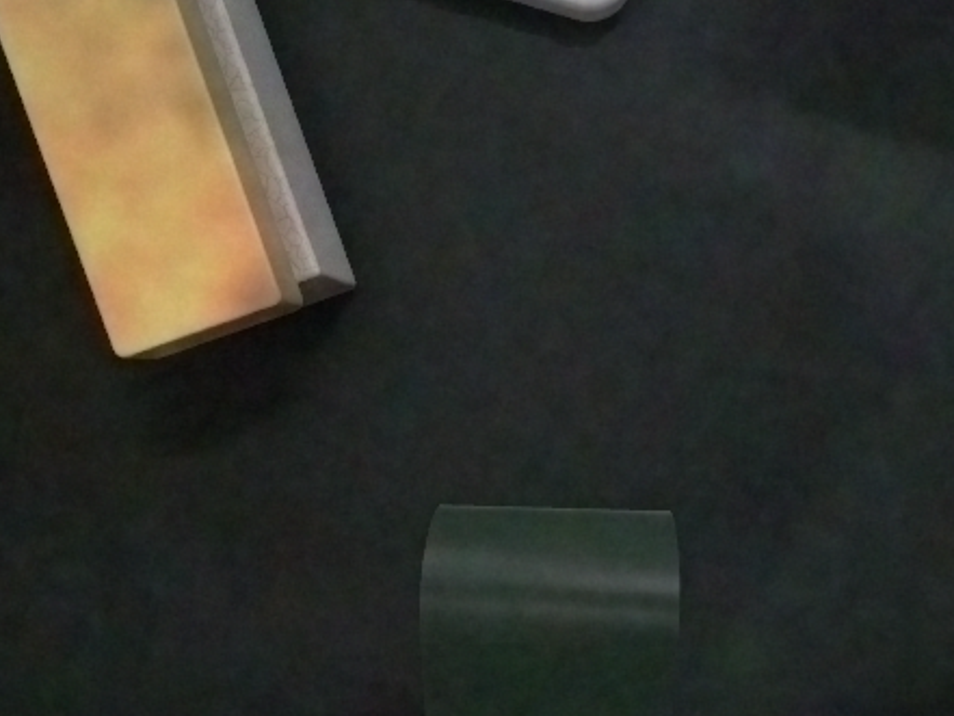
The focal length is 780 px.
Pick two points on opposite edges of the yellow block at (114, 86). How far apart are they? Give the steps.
Real size ≈ 4.3 cm
Endpoints: (28, 118), (265, 31)
Size in pixels = sqrt((265 - 28)^2 + (118 - 31)^2) = 252 px
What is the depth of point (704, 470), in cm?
14.8
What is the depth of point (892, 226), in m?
0.145
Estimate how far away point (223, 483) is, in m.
0.149
